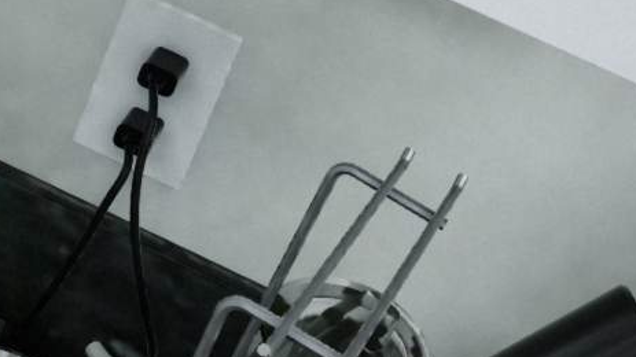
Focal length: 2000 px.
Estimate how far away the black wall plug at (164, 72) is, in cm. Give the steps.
Actual size ≈ 2.5 cm
Edge pixels: (144, 62), (181, 80)
Apparent size = √((181 − 144)² + (80 − 62)²) = 41 px
Distance from the camera = focal length × actual size ÷ apparent size = 2000 × 2.5 ÷ 41 = 122.0 cm
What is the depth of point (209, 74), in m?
1.24
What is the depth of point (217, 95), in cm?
124.2
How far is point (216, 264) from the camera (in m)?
1.29
